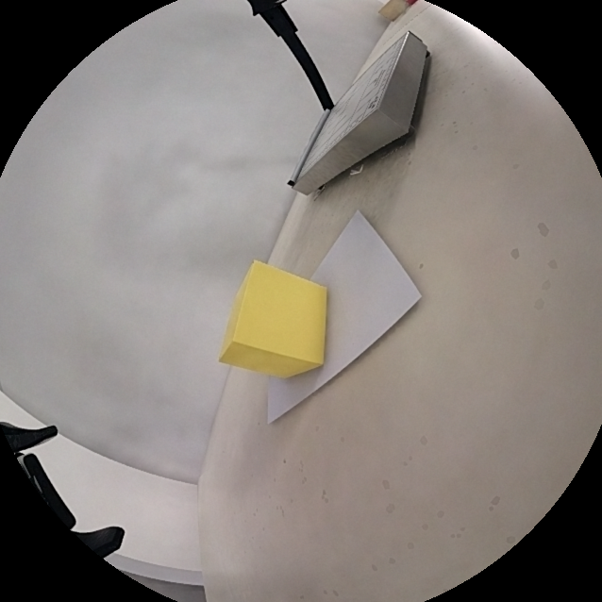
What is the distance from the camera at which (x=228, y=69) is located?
0.340 m

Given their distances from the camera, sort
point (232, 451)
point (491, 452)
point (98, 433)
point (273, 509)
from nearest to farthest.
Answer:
point (491, 452) < point (273, 509) < point (232, 451) < point (98, 433)

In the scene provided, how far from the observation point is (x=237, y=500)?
19.0cm

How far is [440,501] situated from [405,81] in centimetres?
25.1

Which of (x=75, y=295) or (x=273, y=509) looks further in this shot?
(x=75, y=295)

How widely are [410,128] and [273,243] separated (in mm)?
365

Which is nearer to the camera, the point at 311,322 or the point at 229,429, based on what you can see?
the point at 311,322

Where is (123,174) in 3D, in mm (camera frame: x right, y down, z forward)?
(-413, -295, 344)

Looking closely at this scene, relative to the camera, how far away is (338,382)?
12.1 cm

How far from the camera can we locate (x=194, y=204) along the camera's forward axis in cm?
40.7

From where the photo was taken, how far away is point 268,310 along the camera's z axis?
0.446 ft

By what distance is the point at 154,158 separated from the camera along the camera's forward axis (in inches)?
14.36

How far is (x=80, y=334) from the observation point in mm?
383

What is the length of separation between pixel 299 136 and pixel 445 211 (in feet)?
1.553

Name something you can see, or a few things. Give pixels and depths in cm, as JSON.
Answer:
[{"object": "yellow cube", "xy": [294, 337], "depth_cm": 13.6}, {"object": "grey paper cutter", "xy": [367, 101], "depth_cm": 12.6}, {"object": "white paper", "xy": [382, 291], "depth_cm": 11.1}]

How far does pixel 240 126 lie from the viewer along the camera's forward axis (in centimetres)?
38.7

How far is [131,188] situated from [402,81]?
0.544m

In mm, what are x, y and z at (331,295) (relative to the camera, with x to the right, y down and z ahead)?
(22, -4, 160)
